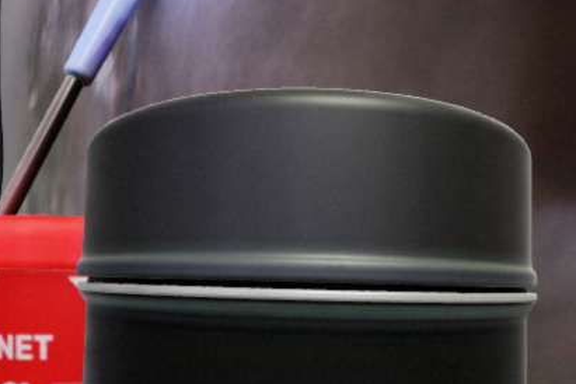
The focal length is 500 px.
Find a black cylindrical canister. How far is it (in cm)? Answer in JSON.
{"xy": [311, 208], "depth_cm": 5.8}
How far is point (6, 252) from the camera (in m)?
0.181
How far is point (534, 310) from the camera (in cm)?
16.6
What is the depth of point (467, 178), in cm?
6.3
